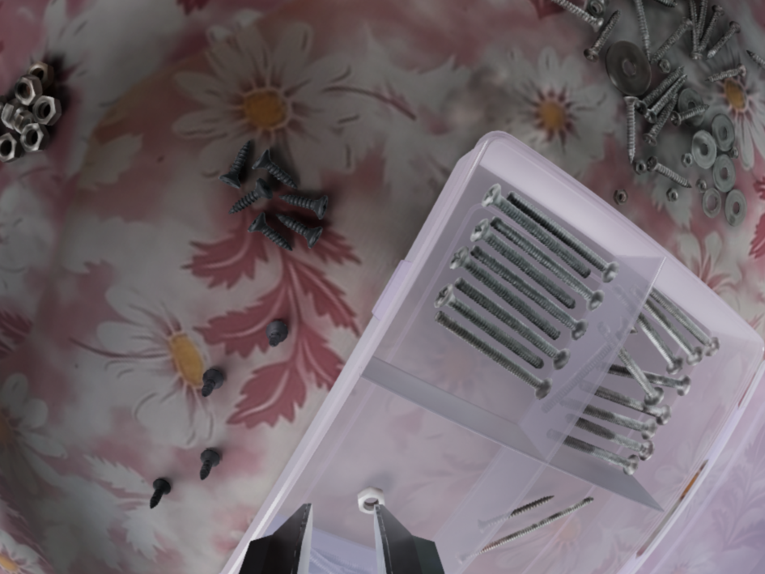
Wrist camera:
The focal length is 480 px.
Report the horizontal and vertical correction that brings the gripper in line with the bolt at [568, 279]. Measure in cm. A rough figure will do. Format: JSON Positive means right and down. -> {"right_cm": 8, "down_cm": -7}
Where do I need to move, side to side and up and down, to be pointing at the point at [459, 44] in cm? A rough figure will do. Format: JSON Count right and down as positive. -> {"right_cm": 4, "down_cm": -15}
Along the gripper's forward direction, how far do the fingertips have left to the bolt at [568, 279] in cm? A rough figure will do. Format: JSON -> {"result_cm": 3}
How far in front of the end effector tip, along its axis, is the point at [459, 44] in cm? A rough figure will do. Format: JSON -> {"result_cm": 2}
